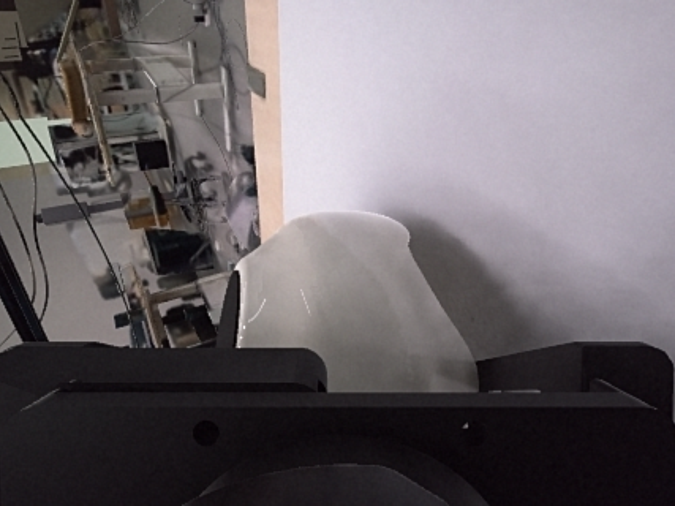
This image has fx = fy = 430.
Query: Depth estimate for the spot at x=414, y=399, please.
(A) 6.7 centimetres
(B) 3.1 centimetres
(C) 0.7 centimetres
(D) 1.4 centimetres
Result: A
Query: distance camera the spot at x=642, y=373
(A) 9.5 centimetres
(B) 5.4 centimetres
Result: A
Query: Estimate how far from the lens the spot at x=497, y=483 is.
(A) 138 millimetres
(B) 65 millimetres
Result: B
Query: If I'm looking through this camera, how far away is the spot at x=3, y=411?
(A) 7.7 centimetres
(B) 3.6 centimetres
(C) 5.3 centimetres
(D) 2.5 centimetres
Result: A
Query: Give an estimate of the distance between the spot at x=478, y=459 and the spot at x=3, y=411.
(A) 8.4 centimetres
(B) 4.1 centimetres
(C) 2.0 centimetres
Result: A
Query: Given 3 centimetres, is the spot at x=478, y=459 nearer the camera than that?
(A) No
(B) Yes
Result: A
